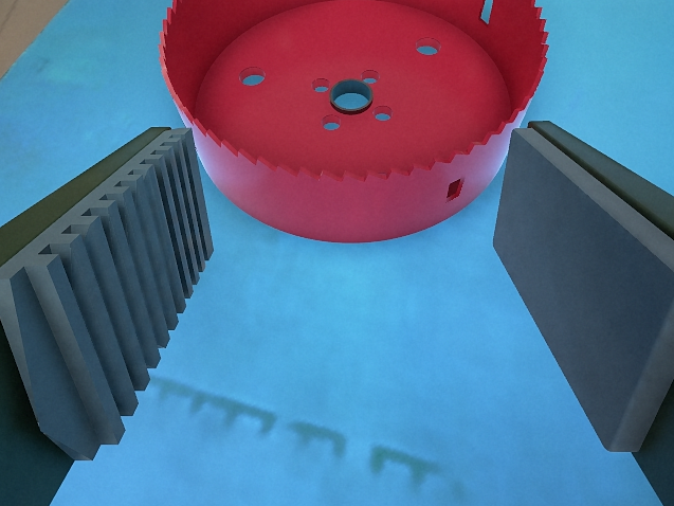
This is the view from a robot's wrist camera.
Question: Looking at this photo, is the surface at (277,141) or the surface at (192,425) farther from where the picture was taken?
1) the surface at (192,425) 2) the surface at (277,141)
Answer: 2)

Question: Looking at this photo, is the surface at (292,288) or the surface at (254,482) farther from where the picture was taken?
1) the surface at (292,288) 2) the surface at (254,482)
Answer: 1)

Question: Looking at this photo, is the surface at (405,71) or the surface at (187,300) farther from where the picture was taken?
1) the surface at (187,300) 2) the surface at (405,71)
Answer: 2)

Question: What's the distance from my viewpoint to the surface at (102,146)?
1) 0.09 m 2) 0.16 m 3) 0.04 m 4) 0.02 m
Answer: 2)

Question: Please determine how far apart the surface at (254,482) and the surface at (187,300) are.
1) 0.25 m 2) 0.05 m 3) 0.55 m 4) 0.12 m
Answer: 2)

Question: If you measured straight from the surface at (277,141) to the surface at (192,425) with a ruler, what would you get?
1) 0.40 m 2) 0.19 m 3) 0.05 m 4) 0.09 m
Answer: 4)

